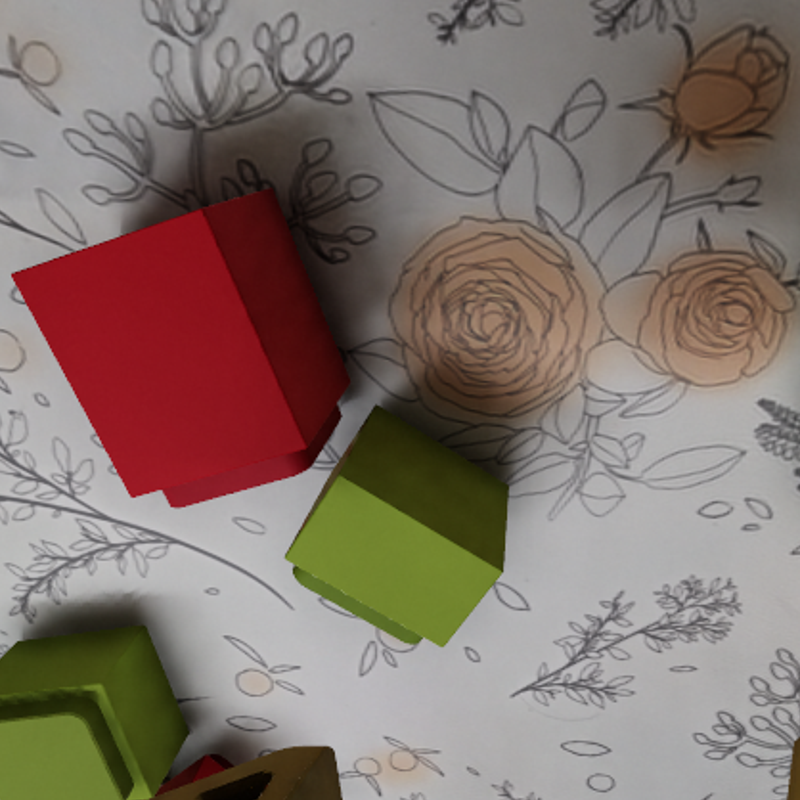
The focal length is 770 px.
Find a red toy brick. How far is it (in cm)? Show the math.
Location: (207, 372)
Edge pixels: (141, 229), (246, 489)
Size in pixels = sqrt((246 - 141)**2 + (489 - 229)**2) = 280 px
Real size ~ 4.3 cm
Depth = focal length * real size / size in pixels = 770 * 4.3 / 280 = 11.8 cm
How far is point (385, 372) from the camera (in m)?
0.150
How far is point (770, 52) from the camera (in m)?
0.127
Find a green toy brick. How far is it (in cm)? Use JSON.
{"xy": [106, 732], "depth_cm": 15.9}
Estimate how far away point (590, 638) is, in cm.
17.0
